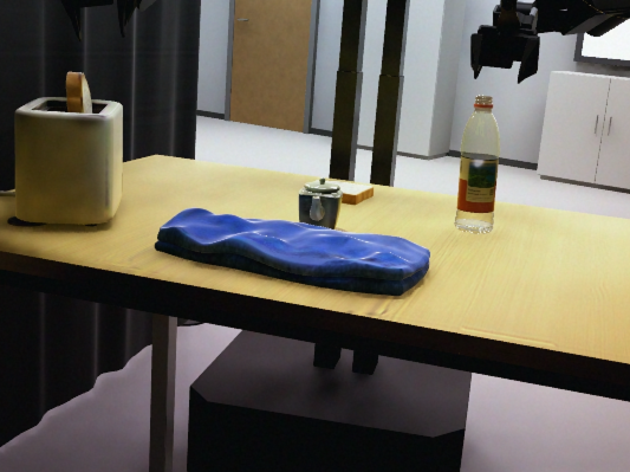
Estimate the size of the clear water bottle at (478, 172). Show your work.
Actual size ≈ 22.2 cm
Edge pixels: (473, 234), (485, 96)
Apparent size = √((485 - 473)² + (234 - 96)²) = 139 px
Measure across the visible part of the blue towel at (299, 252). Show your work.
Actual size ≈ 35.5 cm
Edge pixels: (158, 232), (426, 271)
Apparent size = √((426 - 158)² + (271 - 232)²) = 271 px
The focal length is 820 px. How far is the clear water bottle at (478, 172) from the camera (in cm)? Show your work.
Depth = focal length × actual size / apparent size = 820 × 22.2 / 139 = 131.0 cm
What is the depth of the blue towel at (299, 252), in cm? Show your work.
Depth = focal length × actual size / apparent size = 820 × 35.5 / 271 = 107.4 cm
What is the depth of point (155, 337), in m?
1.810
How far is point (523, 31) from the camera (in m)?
1.408
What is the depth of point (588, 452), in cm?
220.6
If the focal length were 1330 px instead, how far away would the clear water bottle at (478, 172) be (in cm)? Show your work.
Depth = focal length × actual size / apparent size = 1330 × 22.2 / 139 = 212.4 cm
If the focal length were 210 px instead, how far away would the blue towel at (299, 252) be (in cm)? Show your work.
Depth = focal length × actual size / apparent size = 210 × 35.5 / 271 = 27.5 cm
